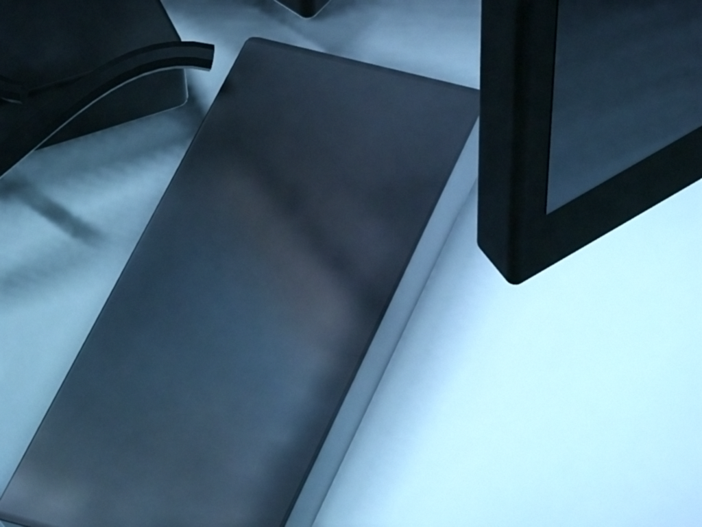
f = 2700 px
Question: please estimate depth for the dark grey rectangular slab at (239, 324)
[1] 593 millimetres [2] 955 millimetres [3] 1539 millimetres [4] 368 millimetres
Answer: 1

Question: Depth of the surface at (140, 482) from the viewer?
[1] 572 millimetres [2] 281 millimetres
Answer: 1

Question: Tell me the distance from the camera to the surface at (457, 276).
[1] 623 millimetres [2] 1302 millimetres
Answer: 1

Question: How far from the camera would you say the surface at (116, 261) is?
[1] 627 millimetres [2] 1034 millimetres [3] 1705 millimetres
Answer: 1

